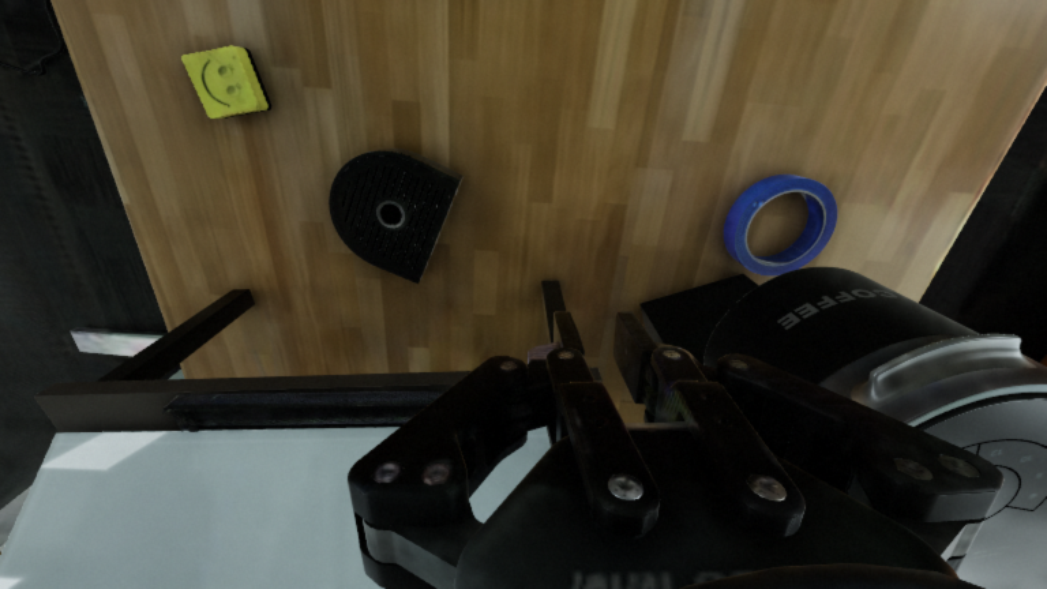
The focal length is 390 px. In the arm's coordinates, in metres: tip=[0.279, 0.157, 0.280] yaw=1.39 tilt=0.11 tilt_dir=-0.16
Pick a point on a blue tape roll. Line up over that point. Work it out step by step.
Blue tape roll: at (758, 191)
Spot straight below the gripper: (548, 197)
Error right in the picture ≈ 0.208 m
Error up in the picture ≈ 0.012 m
Picture right, in the arm's axes = (cos(yaw), sin(yaw)) = (cos(1.39), sin(1.39)) = (0.180, 0.984)
Picture up, in the arm's axes = (-sin(yaw), cos(yaw)) = (-0.984, 0.180)
Move = error right × picture right + error up × picture up = 0.208 × (0.180, 0.984) + 0.012 × (-0.984, 0.180) = (0.026, 0.207) m
Target = tip + move = (0.279, 0.157) + (0.026, 0.207) = (0.305, 0.364) m
Distance to move = √(0.026² + 0.207²) = 0.209 m
Lined up before the move (within 0.02 m)? 0.209 ≥ 0.02, so no
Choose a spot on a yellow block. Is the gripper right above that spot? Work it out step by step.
Yellow block: at (218, 86)
Spot straight below the gripper: (548, 197)
Error right in the picture ≈ -0.296 m
Error up in the picture ≈ 0.100 m
Picture right, in the arm's axes = (cos(yaw), sin(yaw)) = (cos(1.39), sin(1.39)) = (0.180, 0.984)
Picture up, in the arm's axes = (-sin(yaw), cos(yaw)) = (-0.984, 0.180)
Move = error right × picture right + error up × picture up = -0.296 × (0.180, 0.984) + 0.100 × (-0.984, 0.180) = (-0.152, -0.273) m
Target = tip + move = (0.279, 0.157) + (-0.152, -0.273) = (0.127, -0.116) m
Distance to move = √((-0.152)² + (-0.273)²) = 0.312 m
Lined up (within 0.02 m)? 0.312 ≥ 0.02, so no
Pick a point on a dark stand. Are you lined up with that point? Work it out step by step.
Dark stand: at (126, 390)
Spot straight below the gripper: (548, 197)
Error right in the picture ≈ -0.308 m
Error up in the picture ≈ -0.094 m
Picture right, in the arm's axes = (cos(yaw), sin(yaw)) = (cos(1.39), sin(1.39)) = (0.180, 0.984)
Picture up, in the arm's axes = (-sin(yaw), cos(yaw)) = (-0.984, 0.180)
Move = error right × picture right + error up × picture up = -0.308 × (0.180, 0.984) + (-0.094) × (-0.984, 0.180) = (0.037, -0.320) m
Target = tip + move = (0.279, 0.157) + (0.037, -0.320) = (0.316, -0.163) m
Distance to move = √(0.037² + (-0.320)²) = 0.322 m
Lined up (within 0.02 m)? 0.322 ≥ 0.02, so no
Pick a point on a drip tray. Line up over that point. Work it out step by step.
Drip tray: at (341, 190)
Spot straight below the gripper: (548, 197)
Error right in the picture ≈ -0.202 m
Error up in the picture ≈ 0.013 m
Picture right, in the arm's axes = (cos(yaw), sin(yaw)) = (cos(1.39), sin(1.39)) = (0.180, 0.984)
Picture up, in the arm's axes = (-sin(yaw), cos(yaw)) = (-0.984, 0.180)
Move = error right × picture right + error up × picture up = -0.202 × (0.180, 0.984) + 0.013 × (-0.984, 0.180) = (-0.049, -0.196) m
Target = tip + move = (0.279, 0.157) + (-0.049, -0.196) = (0.230, -0.039) m
Distance to move = √((-0.049)² + (-0.196)²) = 0.202 m
Lined up before the move (within 0.02 m)? 0.202 ≥ 0.02, so no
